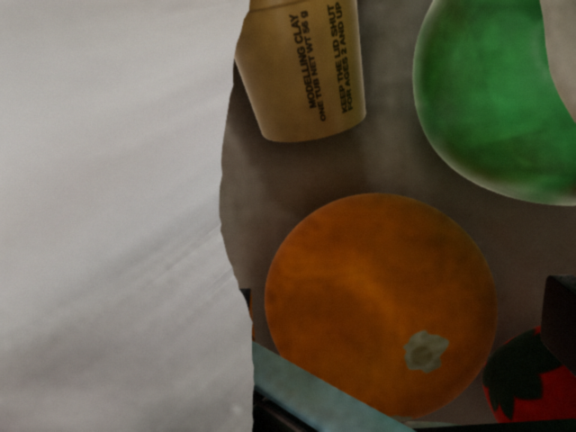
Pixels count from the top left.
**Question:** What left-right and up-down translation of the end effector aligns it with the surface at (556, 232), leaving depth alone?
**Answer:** 7.8 centimeters to the right, then 0.5 centimeters up

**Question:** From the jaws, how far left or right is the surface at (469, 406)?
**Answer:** 4.9 centimeters to the right

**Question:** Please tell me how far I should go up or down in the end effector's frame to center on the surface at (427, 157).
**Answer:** 3.5 centimeters up

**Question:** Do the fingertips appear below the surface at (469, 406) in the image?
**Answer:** no

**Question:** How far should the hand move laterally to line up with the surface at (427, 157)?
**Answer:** 2.3 centimeters to the right

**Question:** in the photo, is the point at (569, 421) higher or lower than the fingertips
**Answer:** lower

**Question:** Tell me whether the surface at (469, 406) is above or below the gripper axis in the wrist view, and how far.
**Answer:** 7.4 centimeters down

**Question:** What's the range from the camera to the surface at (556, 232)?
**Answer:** 21.3 centimeters

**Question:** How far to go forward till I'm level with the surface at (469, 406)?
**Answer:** 4.4 centimeters

